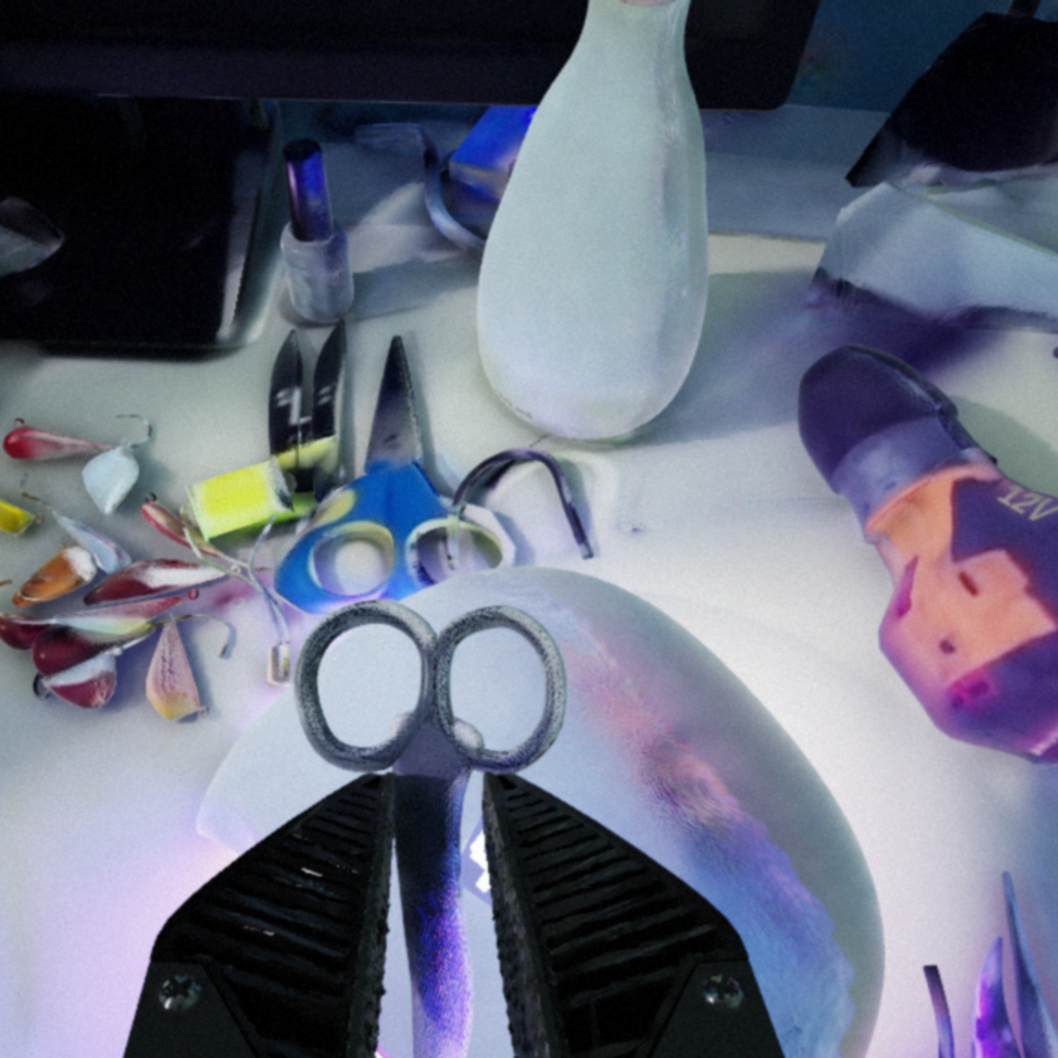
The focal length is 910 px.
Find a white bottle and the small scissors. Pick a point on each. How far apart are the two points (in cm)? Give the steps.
White bottle: pixel (584, 270), depth ≈ 29.0 cm
Small scissors: pixel (429, 797), depth ≈ 15.7 cm
Offset across the image ≈ 14.5 cm
Depth offset = 29.0 - 15.7 = 13.3 cm
Straight-line distance = sqrt(offset across the image^2 + depth offset^2) = sqrt(14.5^2 + 13.3^2) = 19.7 cm
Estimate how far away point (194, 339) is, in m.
0.391
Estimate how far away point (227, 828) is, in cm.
25.2
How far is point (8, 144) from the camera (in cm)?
41.8
